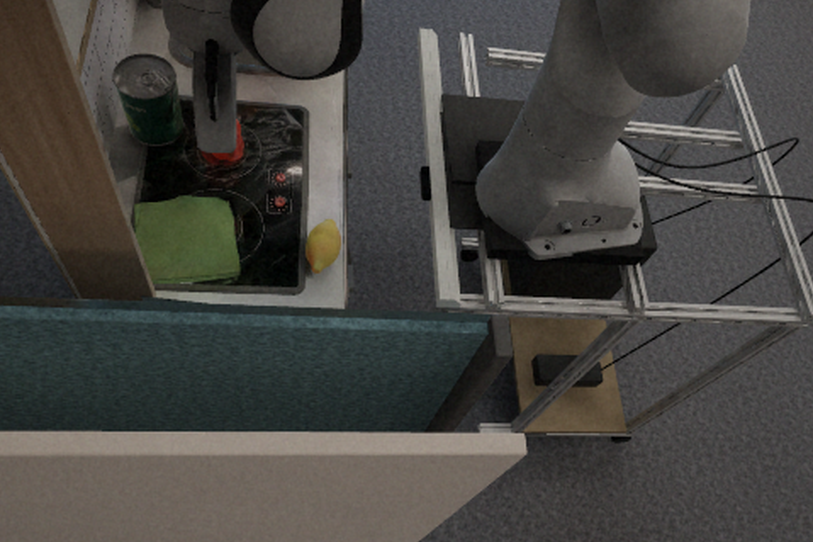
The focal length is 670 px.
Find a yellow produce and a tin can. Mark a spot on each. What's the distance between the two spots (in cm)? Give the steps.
Yellow produce: at (326, 237), depth ≈ 74.9 cm
Tin can: at (131, 77), depth ≈ 74.5 cm
Gap in the image plane ≈ 28.1 cm
Depth gap = 74.9 - 74.5 = 0.4 cm
Total distance = √(gap in the image plane² + depth gap²) = √(28.1² + 0.4²) = 28.1 cm
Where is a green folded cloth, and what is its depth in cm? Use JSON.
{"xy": [179, 228], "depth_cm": 74.1}
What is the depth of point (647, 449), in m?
1.460
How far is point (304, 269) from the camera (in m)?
0.767
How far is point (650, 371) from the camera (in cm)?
154.8
